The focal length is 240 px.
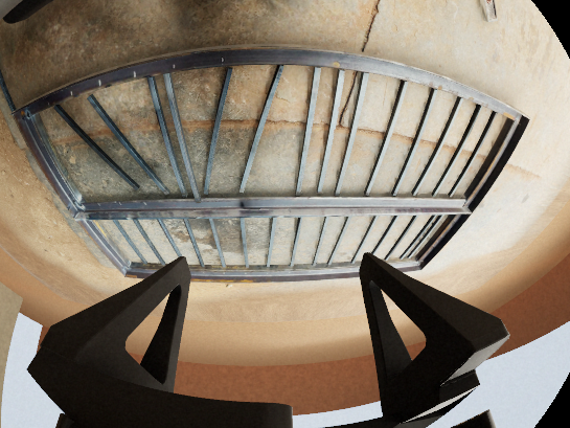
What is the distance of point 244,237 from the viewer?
66.4cm

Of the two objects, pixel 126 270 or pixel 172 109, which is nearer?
pixel 172 109

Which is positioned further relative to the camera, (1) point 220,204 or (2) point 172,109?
(1) point 220,204

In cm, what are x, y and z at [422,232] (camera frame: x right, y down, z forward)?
(47.9, 6.4, 72.8)

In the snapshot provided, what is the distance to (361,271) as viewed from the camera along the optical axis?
0.116m

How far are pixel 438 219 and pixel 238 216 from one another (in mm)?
641

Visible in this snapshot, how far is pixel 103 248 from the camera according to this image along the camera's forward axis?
0.622 meters

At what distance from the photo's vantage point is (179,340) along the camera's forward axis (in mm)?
92

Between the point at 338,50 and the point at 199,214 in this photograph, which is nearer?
the point at 338,50

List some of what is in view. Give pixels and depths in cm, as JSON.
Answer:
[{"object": "grey metal bar", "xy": [189, 173], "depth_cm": 45.0}]

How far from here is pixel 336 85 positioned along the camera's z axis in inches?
14.25

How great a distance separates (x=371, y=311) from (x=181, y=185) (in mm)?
499

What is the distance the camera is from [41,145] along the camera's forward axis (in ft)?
1.057

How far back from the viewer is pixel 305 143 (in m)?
0.448

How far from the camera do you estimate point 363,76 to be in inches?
13.61

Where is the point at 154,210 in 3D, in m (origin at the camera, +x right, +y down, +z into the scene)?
(-0.324, -0.008, 0.523)

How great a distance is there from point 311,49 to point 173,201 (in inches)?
16.99

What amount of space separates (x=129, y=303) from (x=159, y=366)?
42mm
